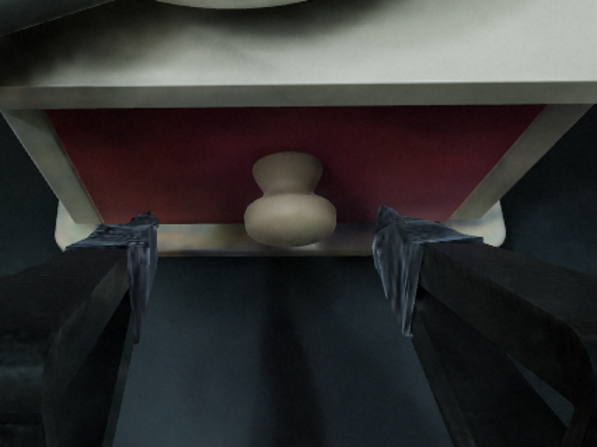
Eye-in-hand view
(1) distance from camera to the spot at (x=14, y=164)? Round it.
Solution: Estimated at 0.23 m.
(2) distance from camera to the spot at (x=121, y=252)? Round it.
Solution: Estimated at 0.12 m.
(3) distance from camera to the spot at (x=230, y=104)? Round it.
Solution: Estimated at 0.13 m.
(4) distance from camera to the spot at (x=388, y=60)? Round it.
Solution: Estimated at 0.12 m.
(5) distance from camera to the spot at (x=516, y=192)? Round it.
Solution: Estimated at 0.24 m.
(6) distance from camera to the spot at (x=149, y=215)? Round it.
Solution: Estimated at 0.15 m.
